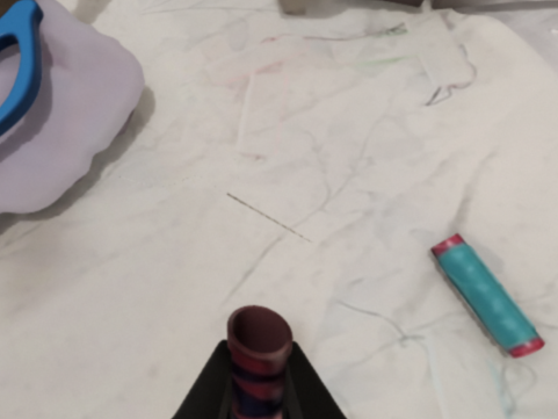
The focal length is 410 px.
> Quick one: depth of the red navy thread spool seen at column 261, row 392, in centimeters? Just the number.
9.7
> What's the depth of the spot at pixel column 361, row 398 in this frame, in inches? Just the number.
7.2
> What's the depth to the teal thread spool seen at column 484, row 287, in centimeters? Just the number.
19.0
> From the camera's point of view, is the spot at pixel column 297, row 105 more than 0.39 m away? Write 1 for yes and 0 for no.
0
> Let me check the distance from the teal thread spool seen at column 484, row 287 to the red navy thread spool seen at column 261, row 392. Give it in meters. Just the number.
0.133
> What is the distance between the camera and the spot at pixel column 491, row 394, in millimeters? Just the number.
188
